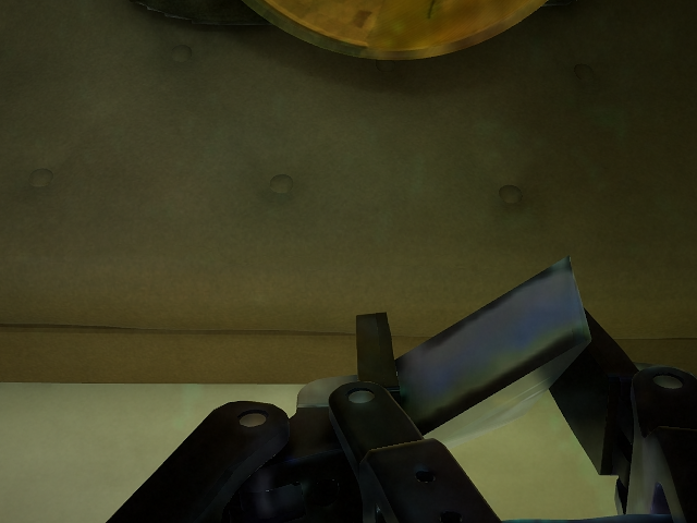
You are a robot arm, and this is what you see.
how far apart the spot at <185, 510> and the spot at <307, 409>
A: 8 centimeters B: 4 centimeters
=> B: 4 centimeters
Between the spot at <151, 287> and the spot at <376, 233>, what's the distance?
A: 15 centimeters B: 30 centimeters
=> A: 15 centimeters
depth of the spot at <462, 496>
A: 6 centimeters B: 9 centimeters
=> B: 9 centimeters
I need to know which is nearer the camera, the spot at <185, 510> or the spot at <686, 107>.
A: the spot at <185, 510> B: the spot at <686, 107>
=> A: the spot at <185, 510>
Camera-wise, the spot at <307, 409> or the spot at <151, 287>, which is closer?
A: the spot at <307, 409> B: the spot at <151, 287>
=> A: the spot at <307, 409>
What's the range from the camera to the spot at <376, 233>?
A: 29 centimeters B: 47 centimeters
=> B: 47 centimeters
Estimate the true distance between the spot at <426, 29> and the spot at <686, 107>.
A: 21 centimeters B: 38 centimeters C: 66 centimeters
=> A: 21 centimeters
